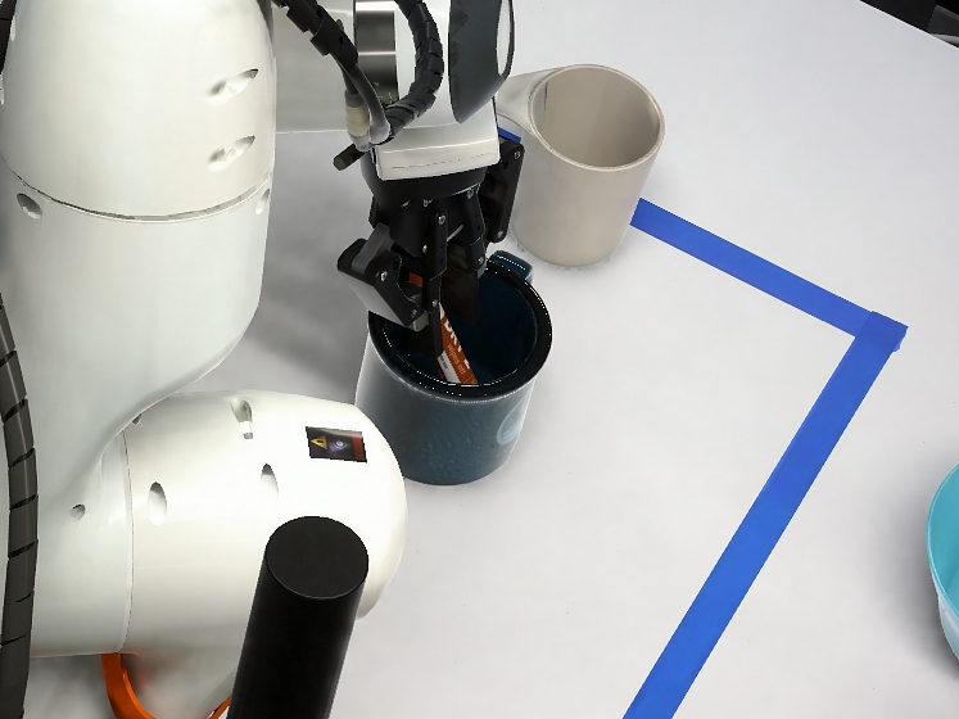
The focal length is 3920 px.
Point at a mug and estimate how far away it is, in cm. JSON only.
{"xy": [604, 127], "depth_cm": 235.0}
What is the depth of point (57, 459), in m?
1.58
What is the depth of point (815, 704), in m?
2.19
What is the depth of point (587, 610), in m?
2.20
